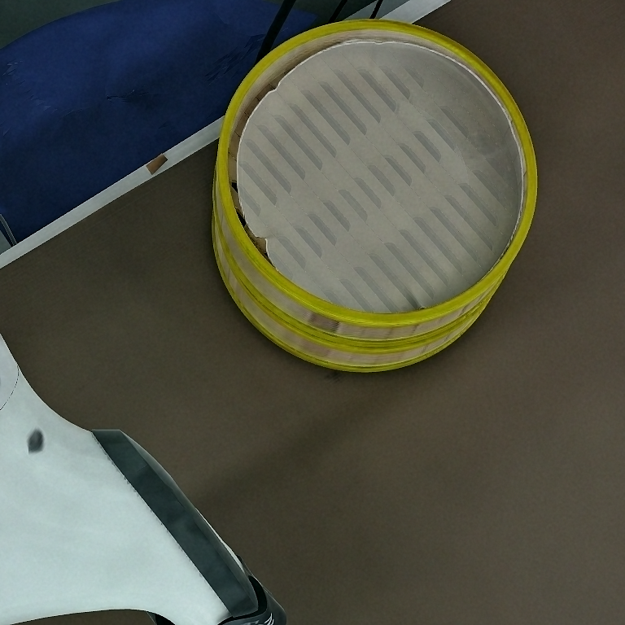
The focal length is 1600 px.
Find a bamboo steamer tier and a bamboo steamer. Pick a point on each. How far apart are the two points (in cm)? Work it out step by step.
Bamboo steamer tier: at (406, 353), depth ≈ 114.1 cm
Bamboo steamer: at (249, 95), depth ≈ 110.8 cm
Gap in the image plane ≈ 21.1 cm
Depth gap = 114.1 - 110.8 = 3.3 cm
Distance = sqrt(gap in the image plane^2 + depth gap^2) = sqrt(21.1^2 + 3.3^2) = 21.4 cm
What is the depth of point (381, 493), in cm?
115.1
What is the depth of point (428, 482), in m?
1.156
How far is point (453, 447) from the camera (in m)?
1.165
